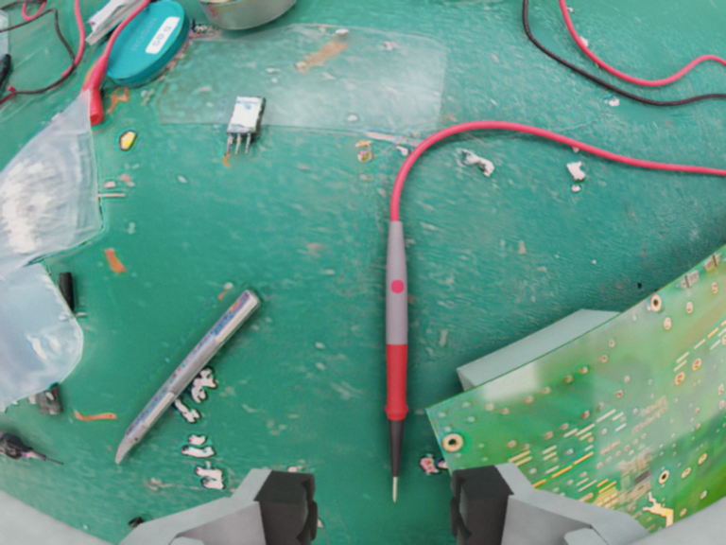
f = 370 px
How far away does the red probe cord near (x=394, y=198) sit from the point where this was shot (mm)? -> Around 165 millimetres.
Given 90 millimetres, is pixel (x=411, y=346) nearer the camera than that? True or false? -> False.
How far is the black probe cord near (x=531, y=39) from where the picture was taken (mm)? -> Around 171 millimetres.
What depth would a depth sensor at the camera report for the multimeter probe near (x=394, y=377) (mm)? -> Around 157 millimetres.
How far does the camera sit from pixel (x=485, y=301) (mm)? -> Around 167 millimetres.
What depth would a depth sensor at the camera report for pixel (x=544, y=18) (mm)? -> Around 174 millimetres.
